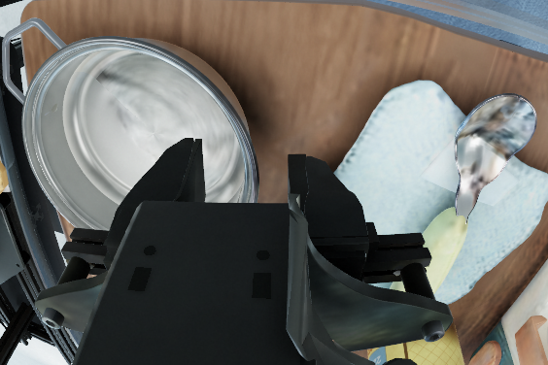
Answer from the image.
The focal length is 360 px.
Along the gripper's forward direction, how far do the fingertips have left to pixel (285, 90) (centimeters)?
Approximately 2.4 cm.
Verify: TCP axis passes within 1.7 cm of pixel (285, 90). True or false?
False.
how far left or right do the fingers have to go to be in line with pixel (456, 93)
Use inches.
Right: 3.3 in.
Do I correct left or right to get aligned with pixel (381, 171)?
Right.
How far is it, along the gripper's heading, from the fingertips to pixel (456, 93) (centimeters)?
Approximately 1.8 cm.
